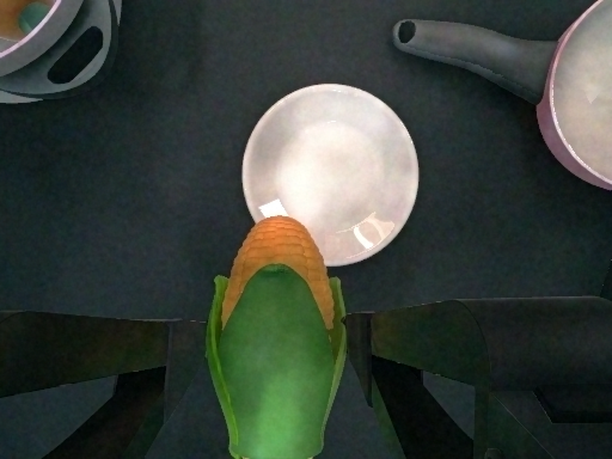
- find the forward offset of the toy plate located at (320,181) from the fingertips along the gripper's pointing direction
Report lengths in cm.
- Approximately 8.7 cm
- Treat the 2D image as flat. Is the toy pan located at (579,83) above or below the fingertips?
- Above
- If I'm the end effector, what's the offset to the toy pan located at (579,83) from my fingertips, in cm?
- Right: 17.6 cm, up: 11.3 cm, forward: 10.9 cm
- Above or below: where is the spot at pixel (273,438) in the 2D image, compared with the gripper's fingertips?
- Below
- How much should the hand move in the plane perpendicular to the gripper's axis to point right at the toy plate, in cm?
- Right: 1.8 cm, up: 5.3 cm
